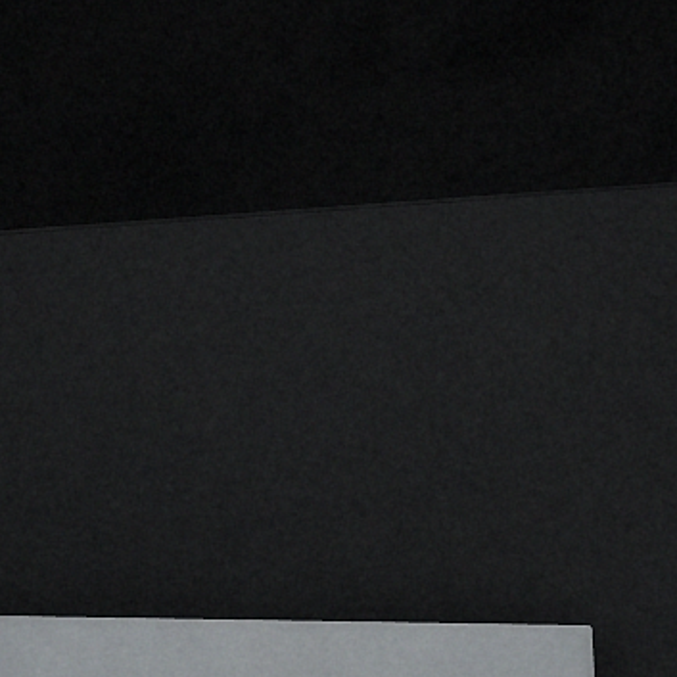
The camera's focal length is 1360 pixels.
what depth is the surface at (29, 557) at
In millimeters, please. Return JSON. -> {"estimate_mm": 264}
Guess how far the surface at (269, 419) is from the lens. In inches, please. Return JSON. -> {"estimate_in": 11.0}
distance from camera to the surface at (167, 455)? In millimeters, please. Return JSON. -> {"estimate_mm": 276}
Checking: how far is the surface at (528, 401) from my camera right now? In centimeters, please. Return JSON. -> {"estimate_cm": 27.9}
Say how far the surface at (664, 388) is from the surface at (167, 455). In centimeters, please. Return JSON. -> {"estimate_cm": 10.3}
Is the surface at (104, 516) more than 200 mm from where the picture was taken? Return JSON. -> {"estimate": true}
